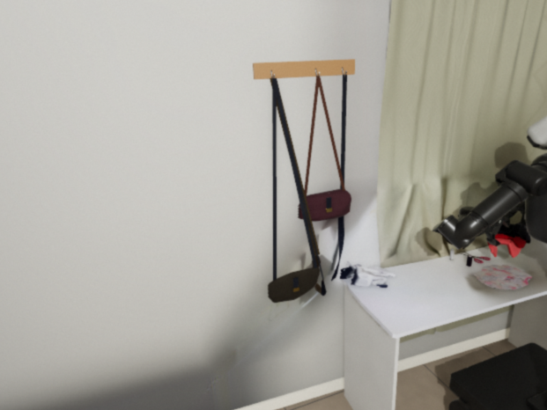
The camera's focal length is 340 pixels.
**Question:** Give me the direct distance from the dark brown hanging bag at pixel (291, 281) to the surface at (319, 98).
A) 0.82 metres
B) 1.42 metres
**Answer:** A

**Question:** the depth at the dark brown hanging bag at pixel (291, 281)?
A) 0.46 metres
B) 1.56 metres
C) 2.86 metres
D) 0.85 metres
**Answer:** B

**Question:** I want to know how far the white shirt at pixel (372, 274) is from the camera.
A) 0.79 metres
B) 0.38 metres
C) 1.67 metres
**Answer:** C

